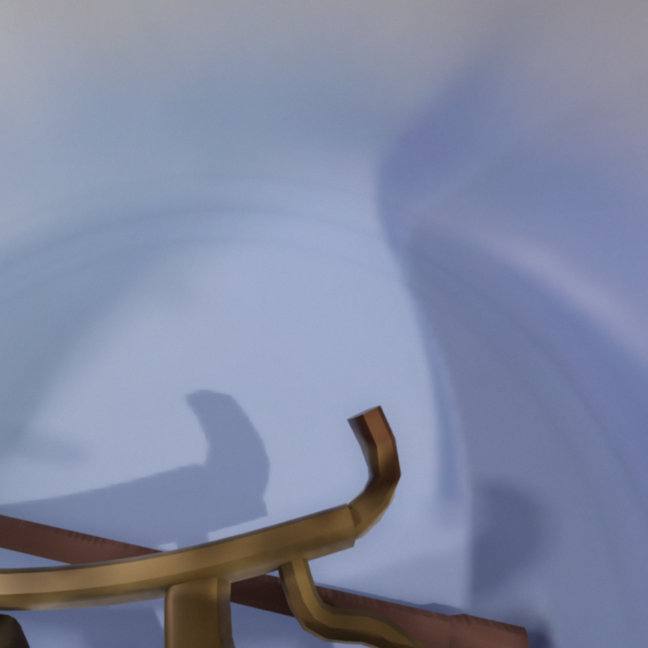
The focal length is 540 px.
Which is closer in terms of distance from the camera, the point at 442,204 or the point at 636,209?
the point at 636,209

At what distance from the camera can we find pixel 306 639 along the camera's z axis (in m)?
0.12

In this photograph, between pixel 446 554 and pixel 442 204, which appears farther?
pixel 442 204

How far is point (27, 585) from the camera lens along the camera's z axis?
0.09m

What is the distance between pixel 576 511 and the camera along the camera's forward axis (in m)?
0.14

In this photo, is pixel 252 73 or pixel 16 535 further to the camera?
pixel 252 73

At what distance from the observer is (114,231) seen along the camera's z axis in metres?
0.17

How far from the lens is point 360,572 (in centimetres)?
12.8

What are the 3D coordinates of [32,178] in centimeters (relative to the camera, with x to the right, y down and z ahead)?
(-8.7, -4.3, 15.9)

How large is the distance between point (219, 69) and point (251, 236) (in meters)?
0.05

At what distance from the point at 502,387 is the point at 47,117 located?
14.9 cm

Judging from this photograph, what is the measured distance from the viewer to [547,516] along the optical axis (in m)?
0.13

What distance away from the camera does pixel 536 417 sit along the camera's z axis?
14.6cm

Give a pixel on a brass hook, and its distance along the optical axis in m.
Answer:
(206, 600), 0.094 m

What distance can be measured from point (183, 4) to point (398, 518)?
14.3 centimetres

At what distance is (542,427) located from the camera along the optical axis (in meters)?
0.14

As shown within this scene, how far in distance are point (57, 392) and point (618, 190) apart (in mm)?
154

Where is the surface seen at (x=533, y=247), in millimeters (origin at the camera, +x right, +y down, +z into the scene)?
(57, -21, 147)
